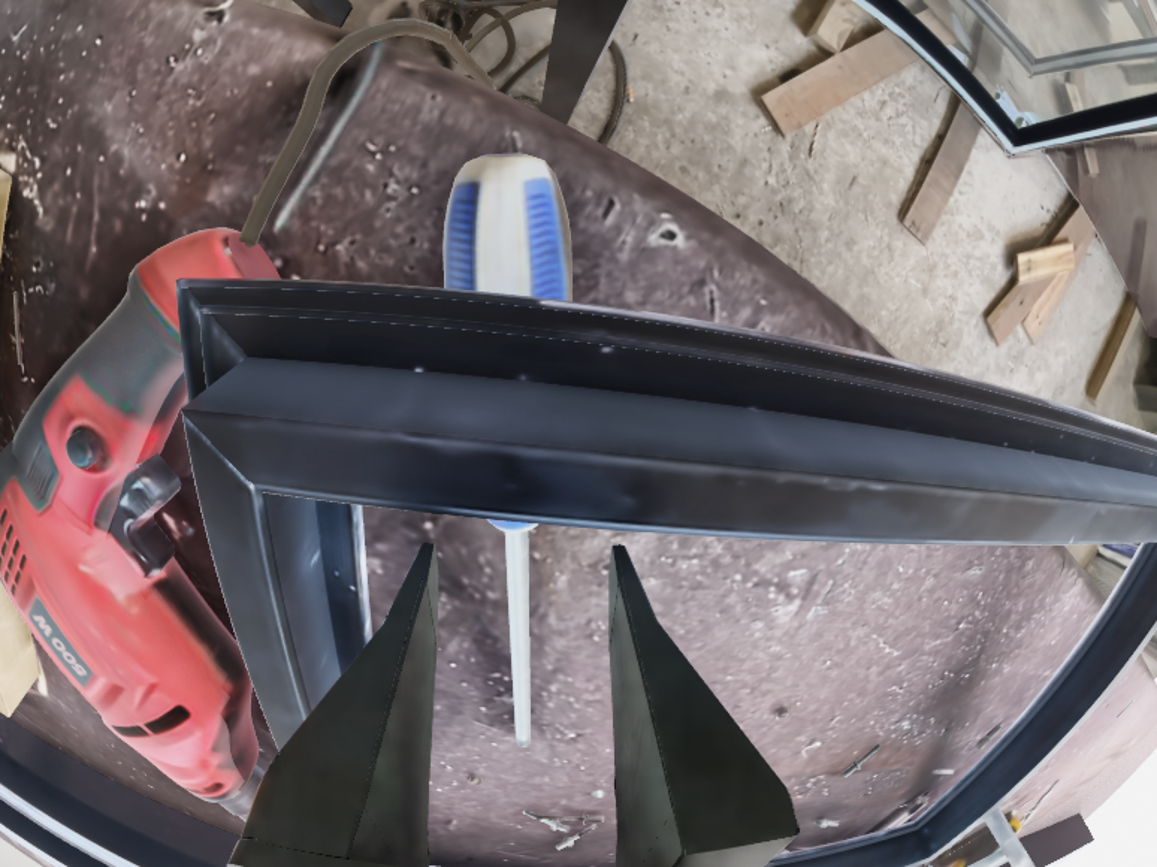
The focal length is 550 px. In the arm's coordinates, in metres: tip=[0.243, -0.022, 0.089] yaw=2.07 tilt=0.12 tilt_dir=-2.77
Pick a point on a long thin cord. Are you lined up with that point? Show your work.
Long thin cord: pixel (328, 63)
Spot straight below the gripper: (524, 522)
Gap right in the image ≈ -0.053 m
Gap up in the image ≈ 0.137 m
Image right, in the arm's axes = (cos(yaw), sin(yaw)) = (cos(2.07), sin(2.07)) = (-0.479, 0.878)
Image up, in the arm's axes = (-sin(yaw), cos(yaw)) = (-0.878, -0.479)
Move = gap right · image right + gap up · image up = -0.053 · (-0.479, 0.878) + 0.137 · (-0.878, -0.479) = (-0.095, -0.112) m
Target = tip + move = (0.243, -0.022) + (-0.095, -0.112) = (0.148, -0.134) m
Length of the move = √((-0.095)² + (-0.112)²) = 0.147 m
Lined up (within 0.02 m)? 0.147 ≥ 0.02, so no
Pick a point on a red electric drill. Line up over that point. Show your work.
Red electric drill: pixel (87, 552)
Spot straight below the gripper: (524, 522)
Gap right in the image ≈ -0.155 m
Gap up in the image ≈ -0.004 m
Image right, in the arm's axes = (cos(yaw), sin(yaw)) = (cos(2.07), sin(2.07)) = (-0.479, 0.878)
Image up, in the arm's axes = (-sin(yaw), cos(yaw)) = (-0.878, -0.479)
Move = gap right · image right + gap up · image up = -0.155 · (-0.479, 0.878) + (-0.004) · (-0.878, -0.479) = (0.078, -0.134) m
Target = tip + move = (0.243, -0.022) + (0.078, -0.134) = (0.321, -0.156) m
Length of the move = √(0.078² + (-0.134)²) = 0.155 m
Lined up already (within 0.02 m)? 0.155 ≥ 0.02, so no
